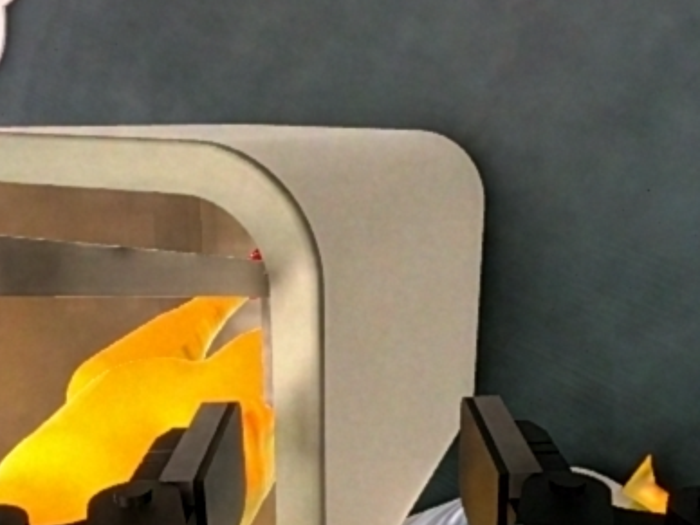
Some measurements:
1. Please compare point column 397, row 331 and point column 206, row 428 and say which is nearer to the camera. Answer in a sentence.
Point column 206, row 428 is closer to the camera.
2. I'm wondering how far point column 397, row 331 is from point column 206, row 428. No need to be exact. Tell me briefly.
Somewhere around 9 cm.
3. Q: distance between point column 552, row 480 and point column 583, row 103? No need to be exact. Tell me briefly.
Close to 21 cm.
